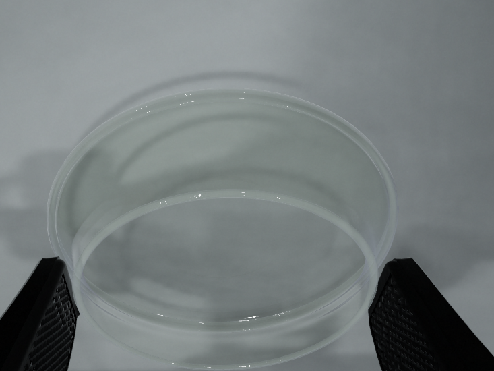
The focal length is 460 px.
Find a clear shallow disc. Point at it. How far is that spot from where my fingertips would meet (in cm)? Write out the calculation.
Where the fingertips would meet: at (222, 284), depth ≈ 11.4 cm
Clear shallow disc: at (173, 238), depth ≈ 12.6 cm
Ahead = object depth − fingertip depth = 12.6 − 11.4 = 1.2 cm
Right of the fingertips ≈ -1.3 cm
Down from the fingertips ≈ -1.0 cm
Straight-line distance = √(ahead² + right² + down²) = √(1.2² + (-1.3)² + (-1.0)²) = 2.0 cm
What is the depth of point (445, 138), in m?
0.111
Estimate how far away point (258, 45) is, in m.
0.096
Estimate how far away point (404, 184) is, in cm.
12.1
